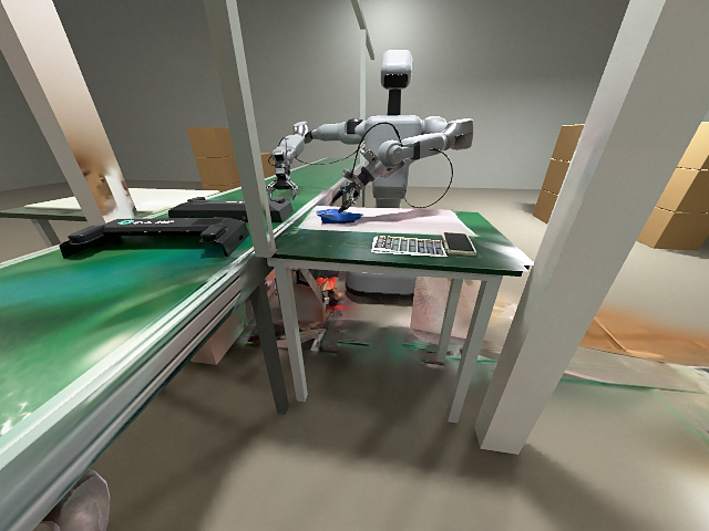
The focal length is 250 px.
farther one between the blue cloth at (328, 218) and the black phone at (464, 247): blue cloth
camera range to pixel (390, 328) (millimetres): 1622
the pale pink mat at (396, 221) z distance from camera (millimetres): 1022
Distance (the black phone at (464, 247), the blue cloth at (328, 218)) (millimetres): 504
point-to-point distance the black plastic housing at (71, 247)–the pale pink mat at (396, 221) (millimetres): 1060
